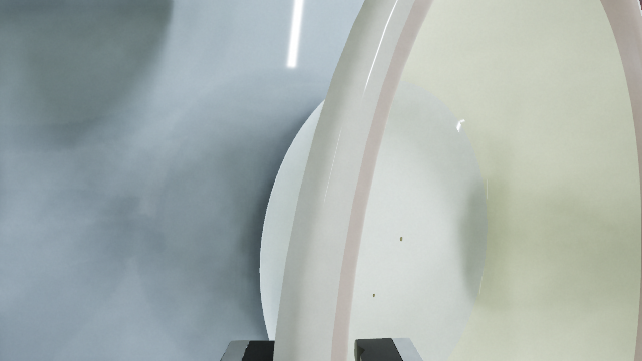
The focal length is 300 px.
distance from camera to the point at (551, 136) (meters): 0.270
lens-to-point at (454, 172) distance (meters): 0.303
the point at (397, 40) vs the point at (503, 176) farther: point at (503, 176)
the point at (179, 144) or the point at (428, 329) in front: point at (179, 144)
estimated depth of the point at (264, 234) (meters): 0.159
